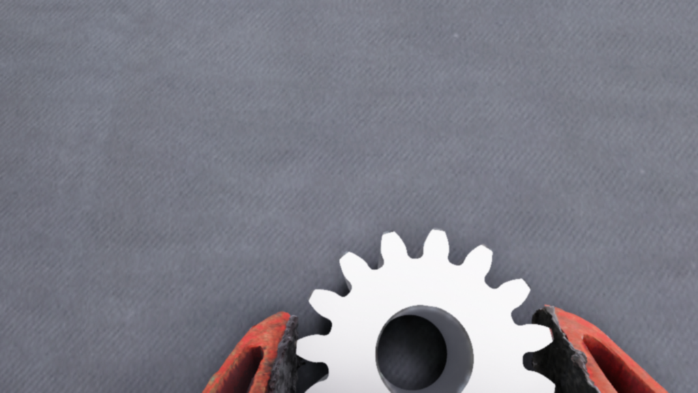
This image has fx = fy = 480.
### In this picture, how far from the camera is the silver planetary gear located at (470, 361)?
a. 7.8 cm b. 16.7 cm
a. 7.8 cm

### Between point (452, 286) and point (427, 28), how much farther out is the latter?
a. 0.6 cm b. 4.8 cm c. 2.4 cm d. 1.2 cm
b. 4.8 cm

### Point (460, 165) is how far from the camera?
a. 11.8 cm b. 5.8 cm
a. 11.8 cm

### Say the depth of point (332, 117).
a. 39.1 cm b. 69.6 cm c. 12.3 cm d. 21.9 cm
c. 12.3 cm

